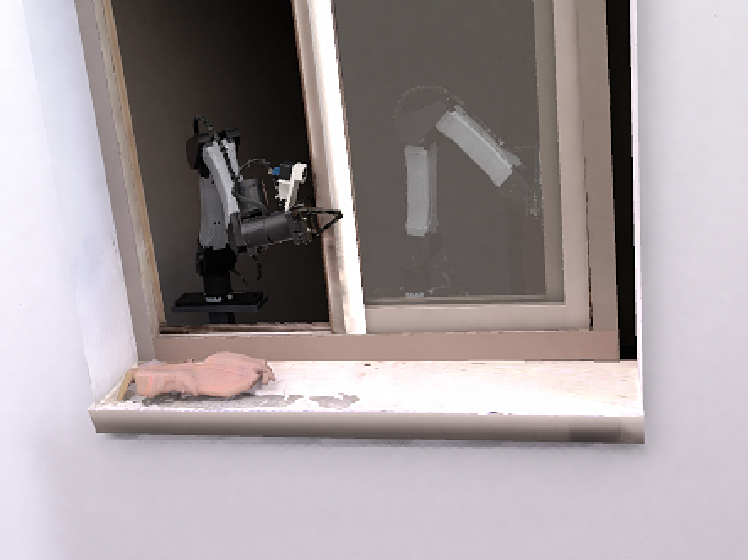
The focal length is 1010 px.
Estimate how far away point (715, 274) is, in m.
1.516
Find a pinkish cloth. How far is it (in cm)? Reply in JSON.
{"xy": [193, 378], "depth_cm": 180.2}
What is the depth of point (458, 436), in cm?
167.7
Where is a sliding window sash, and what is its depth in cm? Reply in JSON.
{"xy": [470, 215], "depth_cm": 177.2}
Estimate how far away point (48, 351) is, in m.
1.854
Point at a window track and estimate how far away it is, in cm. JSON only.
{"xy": [382, 346], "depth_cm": 186.7}
